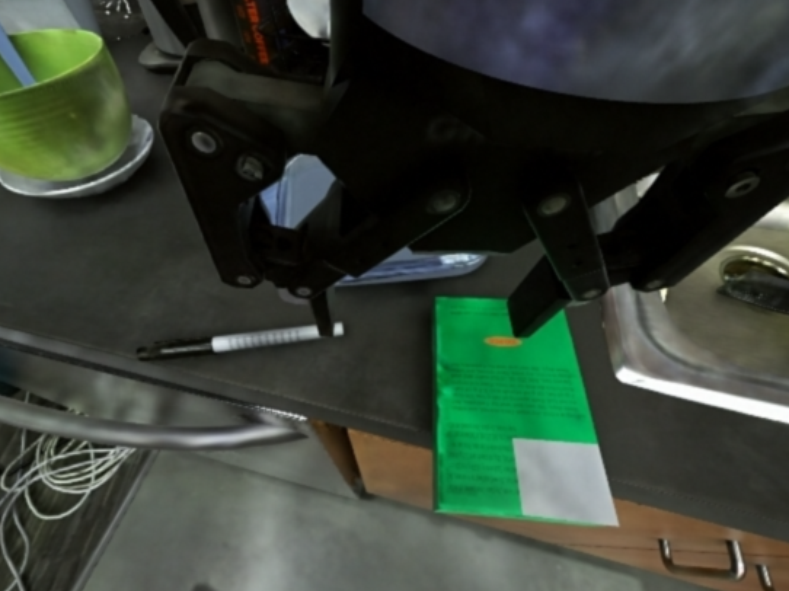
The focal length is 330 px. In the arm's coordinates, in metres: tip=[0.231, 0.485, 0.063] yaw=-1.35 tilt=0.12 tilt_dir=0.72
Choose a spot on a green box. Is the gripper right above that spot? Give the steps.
Green box: at (481, 412)
Spot straight below the gripper: (410, 372)
Gap right in the image ≈ 0.033 m
Gap up in the image ≈ -0.034 m
Image right, in the arm's axes = (cos(yaw), sin(yaw)) = (cos(-1.35), sin(-1.35)) = (0.219, -0.976)
Image up, in the arm's axes = (-sin(yaw), cos(yaw)) = (0.976, 0.219)
Move = gap right × image right + gap up × image up = 0.033 × (0.219, -0.976) + (-0.034) × (0.976, 0.219) = (-0.026, -0.040) m
Goal = tip + move = (0.231, 0.485) + (-0.026, -0.040) = (0.205, 0.445) m
Length of the move = √((-0.026)² + (-0.040)²) = 0.048 m
Lined up (within 0.02 m)? 0.048 ≥ 0.02, so no
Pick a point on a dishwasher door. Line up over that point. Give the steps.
Dishwasher door: at (118, 425)
Spot straight below the gripper: (410, 372)
Gap right in the image ≈ -0.244 m
Gap up in the image ≈ -0.008 m
Image right, in the arm's axes = (cos(yaw), sin(yaw)) = (cos(-1.35), sin(-1.35)) = (0.219, -0.976)
Image up, in the arm's axes = (-sin(yaw), cos(yaw)) = (0.976, 0.219)
Move = gap right × image right + gap up × image up = -0.244 × (0.219, -0.976) + (-0.008) × (0.976, 0.219) = (-0.061, 0.236) m
Goal = tip + move = (0.231, 0.485) + (-0.061, 0.236) = (0.170, 0.721) m
Length of the move = √((-0.061)² + 0.236²) = 0.244 m
Lined up before moving (within 0.02 m)? 0.244 ≥ 0.02, so no
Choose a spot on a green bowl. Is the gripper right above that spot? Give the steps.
Green bowl: at (80, 104)
Spot straight below the gripper: (410, 372)
Gap right in the image ≈ -0.248 m
Gap up in the image ≈ 0.199 m
Image right, in the arm's axes = (cos(yaw), sin(yaw)) = (cos(-1.35), sin(-1.35)) = (0.219, -0.976)
Image up, in the arm's axes = (-sin(yaw), cos(yaw)) = (0.976, 0.219)
Move = gap right × image right + gap up × image up = -0.248 × (0.219, -0.976) + 0.199 × (0.976, 0.219) = (0.140, 0.286) m
Goal = tip + move = (0.231, 0.485) + (0.140, 0.286) = (0.371, 0.771) m
Length of the move = √(0.140² + 0.286²) = 0.318 m
Lined up (within 0.02 m)? 0.318 ≥ 0.02, so no
